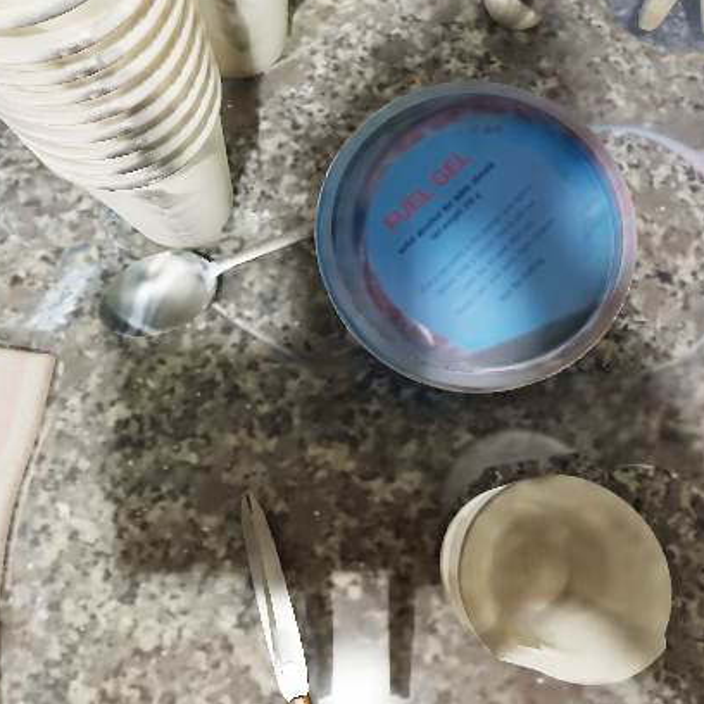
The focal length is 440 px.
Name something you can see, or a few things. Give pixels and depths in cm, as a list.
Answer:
- paper cup (590, 620): 12.4 cm
- metal spoon (183, 289): 17.4 cm

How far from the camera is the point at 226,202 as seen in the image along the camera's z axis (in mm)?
176

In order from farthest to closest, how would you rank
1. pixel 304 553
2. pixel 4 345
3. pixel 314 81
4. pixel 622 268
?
pixel 314 81, pixel 4 345, pixel 304 553, pixel 622 268

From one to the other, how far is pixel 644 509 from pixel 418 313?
0.380 feet

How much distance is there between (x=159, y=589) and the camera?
14.6 centimetres

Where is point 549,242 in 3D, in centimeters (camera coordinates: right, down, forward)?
(5.6, -2.9, 13.0)

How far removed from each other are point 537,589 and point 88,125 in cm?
17.8

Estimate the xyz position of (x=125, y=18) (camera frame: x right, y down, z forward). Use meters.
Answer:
(-0.044, -0.062, 0.100)

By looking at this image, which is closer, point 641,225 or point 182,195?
point 182,195

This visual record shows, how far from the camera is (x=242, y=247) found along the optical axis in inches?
7.12

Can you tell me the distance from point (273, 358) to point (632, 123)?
0.566 feet

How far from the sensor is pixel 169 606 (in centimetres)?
14.4

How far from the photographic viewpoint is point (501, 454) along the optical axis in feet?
0.517

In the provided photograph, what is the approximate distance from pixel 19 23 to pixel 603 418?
18.7 cm

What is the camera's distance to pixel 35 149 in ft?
0.422

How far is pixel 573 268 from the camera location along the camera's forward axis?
128mm

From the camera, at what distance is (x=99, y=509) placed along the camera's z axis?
0.154 meters

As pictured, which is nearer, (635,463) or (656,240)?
(635,463)
